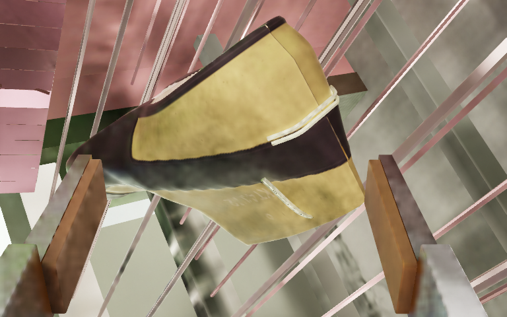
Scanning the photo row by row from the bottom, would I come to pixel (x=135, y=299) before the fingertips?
yes

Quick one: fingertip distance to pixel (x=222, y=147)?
96 millimetres

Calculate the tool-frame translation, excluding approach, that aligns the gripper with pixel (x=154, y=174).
left by 47 millimetres, down by 73 millimetres

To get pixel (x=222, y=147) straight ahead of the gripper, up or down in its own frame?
down

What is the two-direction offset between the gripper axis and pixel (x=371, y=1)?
right by 113 millimetres, down by 58 millimetres

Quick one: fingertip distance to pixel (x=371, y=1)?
419 millimetres

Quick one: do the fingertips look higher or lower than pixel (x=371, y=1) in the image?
lower

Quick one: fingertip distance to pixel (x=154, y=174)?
151 millimetres

